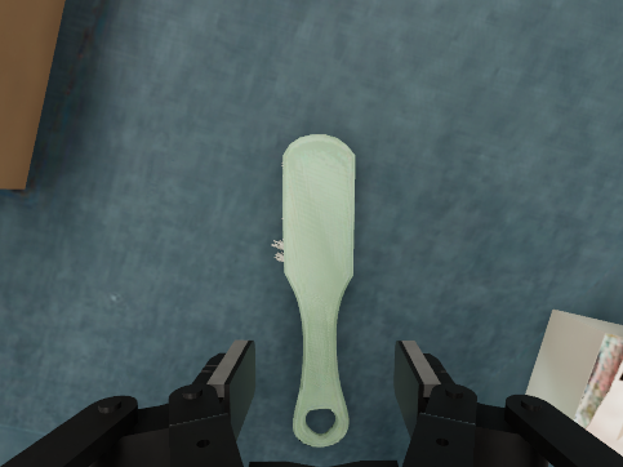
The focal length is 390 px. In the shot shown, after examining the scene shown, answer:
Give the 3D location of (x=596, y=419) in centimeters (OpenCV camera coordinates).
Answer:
(13.2, 8.7, 16.7)

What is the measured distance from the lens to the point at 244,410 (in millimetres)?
132

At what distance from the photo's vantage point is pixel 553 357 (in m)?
0.193

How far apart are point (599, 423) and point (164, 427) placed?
7.35 inches

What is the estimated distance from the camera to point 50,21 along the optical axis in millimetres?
195

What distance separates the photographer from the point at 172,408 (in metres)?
0.099

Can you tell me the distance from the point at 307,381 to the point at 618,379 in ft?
0.478

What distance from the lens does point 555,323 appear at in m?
0.199

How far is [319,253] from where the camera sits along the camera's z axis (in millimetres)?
190

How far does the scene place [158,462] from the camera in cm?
9.9

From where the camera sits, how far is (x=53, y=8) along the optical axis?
194 mm

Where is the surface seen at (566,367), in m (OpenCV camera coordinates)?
(0.128, 0.067, 0.182)

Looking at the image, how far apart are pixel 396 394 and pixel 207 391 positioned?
7.2 cm
